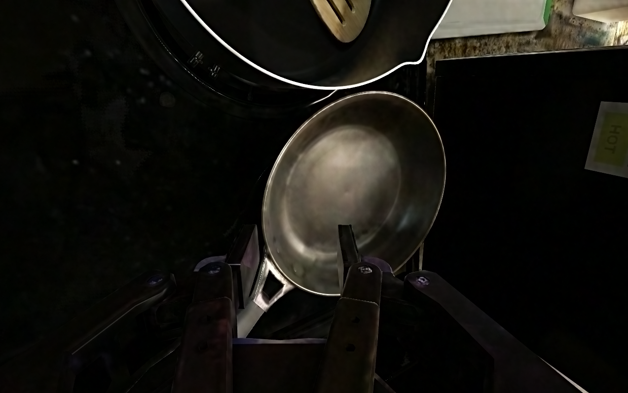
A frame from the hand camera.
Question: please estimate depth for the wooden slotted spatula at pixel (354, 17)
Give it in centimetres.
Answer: Somewhere near 26.1 cm.

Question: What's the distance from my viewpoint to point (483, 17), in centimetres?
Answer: Estimated at 41.6 cm.

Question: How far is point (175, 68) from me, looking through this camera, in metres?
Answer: The depth is 0.236 m.

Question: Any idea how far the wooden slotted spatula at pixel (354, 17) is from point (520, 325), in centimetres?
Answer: The distance is about 39.3 cm.

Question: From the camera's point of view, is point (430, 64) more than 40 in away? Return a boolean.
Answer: false

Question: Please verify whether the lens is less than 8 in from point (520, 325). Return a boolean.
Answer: false

